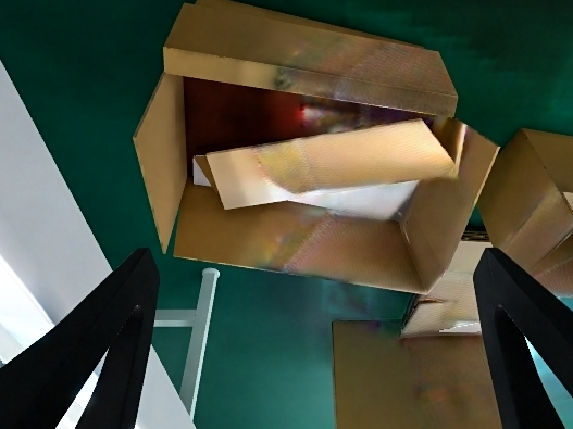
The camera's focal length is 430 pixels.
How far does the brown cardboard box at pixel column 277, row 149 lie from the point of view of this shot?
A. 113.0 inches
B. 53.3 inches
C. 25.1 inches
C.
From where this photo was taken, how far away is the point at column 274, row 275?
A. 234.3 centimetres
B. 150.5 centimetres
B.
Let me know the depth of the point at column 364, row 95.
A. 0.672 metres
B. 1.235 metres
A.
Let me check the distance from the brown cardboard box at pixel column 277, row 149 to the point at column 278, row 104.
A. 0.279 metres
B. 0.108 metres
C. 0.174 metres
C.
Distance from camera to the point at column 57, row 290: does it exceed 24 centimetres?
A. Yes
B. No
A.
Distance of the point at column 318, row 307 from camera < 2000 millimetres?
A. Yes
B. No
A.
